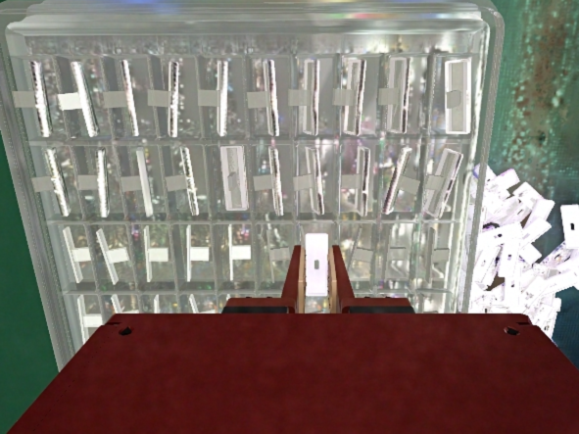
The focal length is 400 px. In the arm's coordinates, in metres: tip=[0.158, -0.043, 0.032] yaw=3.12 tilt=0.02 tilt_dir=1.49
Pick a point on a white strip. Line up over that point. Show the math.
White strip: at (562, 281)
Spot straight below the gripper: (316, 253)
Gap right in the image ≈ 0.196 m
Gap up in the image ≈ -0.058 m
Image right, in the arm's axes = (cos(yaw), sin(yaw)) = (cos(3.12), sin(3.12)) = (-1.000, 0.022)
Image up, in the arm's axes = (-sin(yaw), cos(yaw)) = (-0.022, -1.000)
Move = gap right × image right + gap up × image up = 0.196 × (-1.000, 0.022) + (-0.058) × (-0.022, -1.000) = (-0.195, 0.062) m
Target = tip + move = (0.158, -0.043) + (-0.195, 0.062) = (-0.037, 0.019) m
Distance to move = √((-0.195)² + 0.062²) = 0.205 m
Lined up before the move (within 0.02 m)? 0.205 ≥ 0.02, so no
